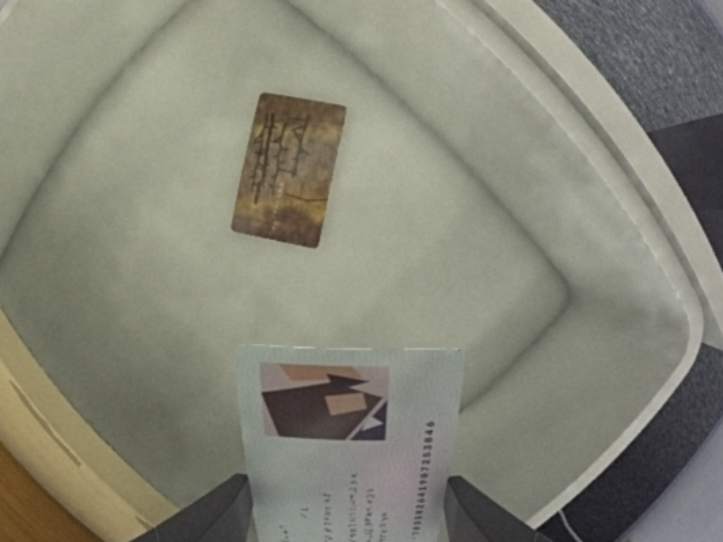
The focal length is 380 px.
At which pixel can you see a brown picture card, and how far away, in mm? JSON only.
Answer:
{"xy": [297, 147], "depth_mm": 209}

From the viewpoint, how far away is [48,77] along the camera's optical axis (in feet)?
0.485

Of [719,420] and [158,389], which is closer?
[158,389]

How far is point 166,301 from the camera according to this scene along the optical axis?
0.224 meters

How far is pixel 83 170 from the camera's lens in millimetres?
209

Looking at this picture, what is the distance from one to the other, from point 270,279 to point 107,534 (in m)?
0.164

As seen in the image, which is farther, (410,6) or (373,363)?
(410,6)

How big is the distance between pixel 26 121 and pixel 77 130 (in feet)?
0.160

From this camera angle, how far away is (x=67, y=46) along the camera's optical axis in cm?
14.3

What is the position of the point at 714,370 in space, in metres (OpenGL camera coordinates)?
(1.219, -0.394, -0.895)

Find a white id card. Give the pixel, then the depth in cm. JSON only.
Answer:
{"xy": [324, 427], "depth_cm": 8.9}

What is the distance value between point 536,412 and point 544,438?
0.020 meters

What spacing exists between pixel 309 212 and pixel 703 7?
1576 mm

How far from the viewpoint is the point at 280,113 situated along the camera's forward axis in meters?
0.205

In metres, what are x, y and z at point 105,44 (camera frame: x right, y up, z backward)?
(-0.160, 0.135, -0.166)

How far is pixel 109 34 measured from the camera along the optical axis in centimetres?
16.3

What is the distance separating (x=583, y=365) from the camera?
17.8cm

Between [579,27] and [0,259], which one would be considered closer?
[0,259]

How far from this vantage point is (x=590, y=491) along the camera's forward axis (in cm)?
93.9
